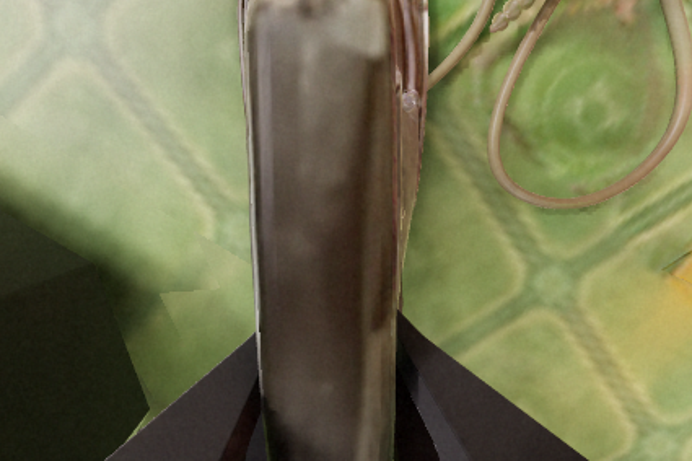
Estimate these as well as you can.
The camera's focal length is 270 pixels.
Question: Quick one: lateral offset from the jaws to the brown power cord near (674, 33)? Roughly is fine.
Answer: Centering the tool tip on the brown power cord near (674, 33) calls for a sideways translation of 0.18m right.

Question: The brown power cord near (674, 33): how far in front of the fingers, along the direction the hand points? Roughly is fine.
Answer: The forward offset of the brown power cord near (674, 33) from the gripper's fingertips along the gripper's axis is 0.10m.

Question: In the wrist cam view, is the brown power cord near (674, 33) up or down from where the gripper points, and by how much? Roughly is fine.
Answer: To line the gripper up with the brown power cord near (674, 33) in its own frame, it must move 0.10m up.

